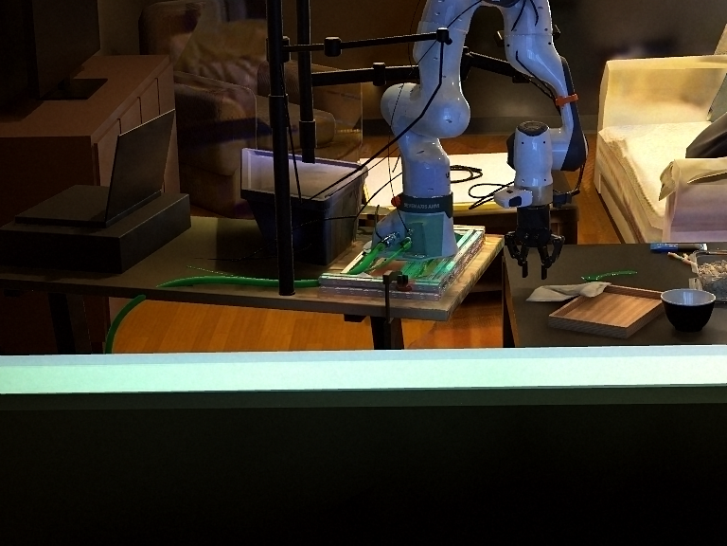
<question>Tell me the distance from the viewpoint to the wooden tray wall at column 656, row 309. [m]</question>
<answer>3.64 metres.</answer>
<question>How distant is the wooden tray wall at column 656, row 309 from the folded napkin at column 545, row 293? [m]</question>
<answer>0.28 metres.</answer>
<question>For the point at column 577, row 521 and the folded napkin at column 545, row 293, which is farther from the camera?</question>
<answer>The folded napkin at column 545, row 293.</answer>
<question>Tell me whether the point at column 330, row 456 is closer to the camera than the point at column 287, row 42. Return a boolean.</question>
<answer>True</answer>
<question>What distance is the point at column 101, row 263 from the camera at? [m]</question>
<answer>3.90 metres.</answer>
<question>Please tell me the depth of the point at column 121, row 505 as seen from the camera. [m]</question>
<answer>2.60 metres.</answer>
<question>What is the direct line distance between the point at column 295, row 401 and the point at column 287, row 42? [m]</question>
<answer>1.22 metres.</answer>
